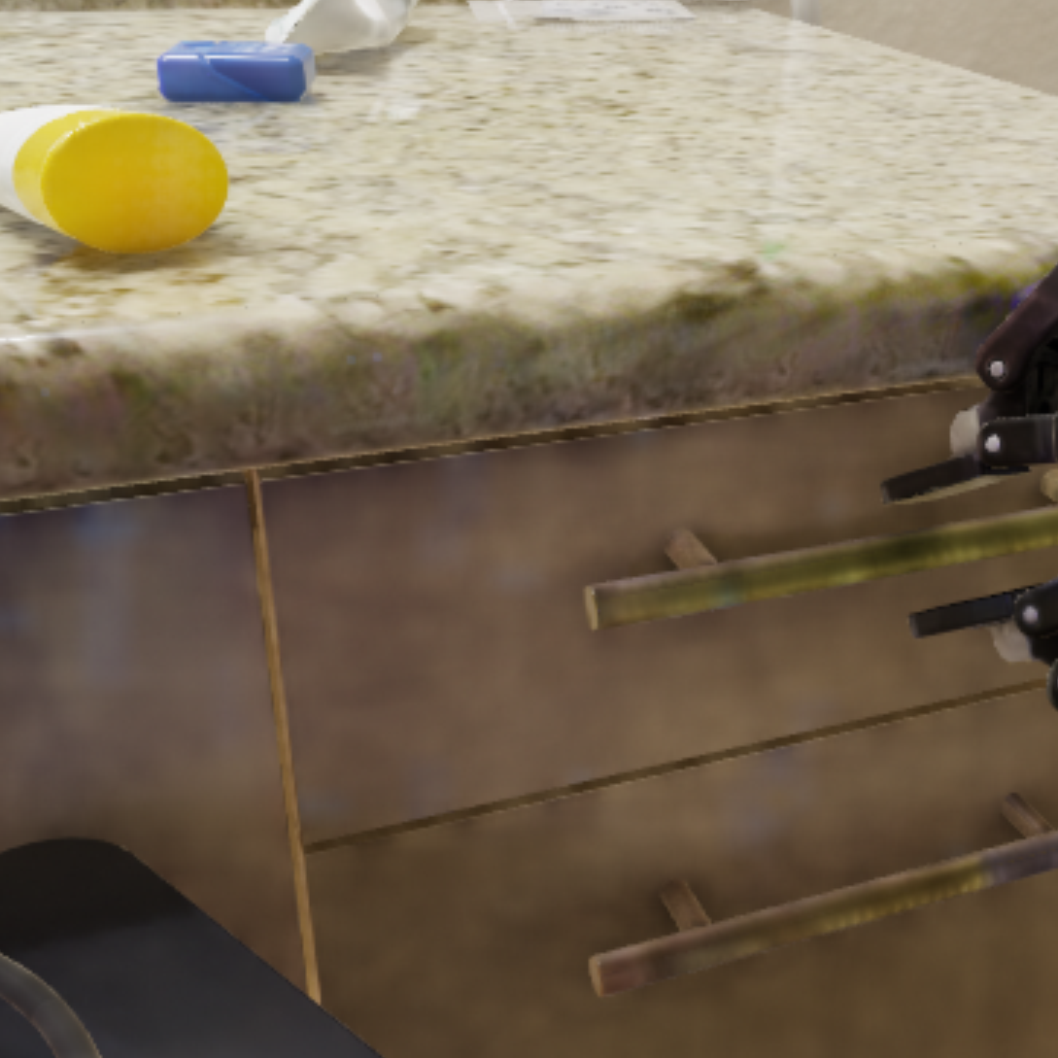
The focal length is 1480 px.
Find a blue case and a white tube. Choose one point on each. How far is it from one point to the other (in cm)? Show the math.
Blue case: at (287, 85), depth ≈ 53.8 cm
White tube: at (88, 185), depth ≈ 34.2 cm
Offset across the image ≈ 8.1 cm
Depth offset = 53.8 − 34.2 = 19.6 cm
Distance = √(offset across the image² + depth offset²) = √(8.1² + 19.6²) = 21.2 cm
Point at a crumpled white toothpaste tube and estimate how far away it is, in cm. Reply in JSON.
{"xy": [377, 13], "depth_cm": 65.0}
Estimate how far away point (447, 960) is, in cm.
44.2
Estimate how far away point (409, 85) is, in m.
0.590
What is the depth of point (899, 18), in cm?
97.2
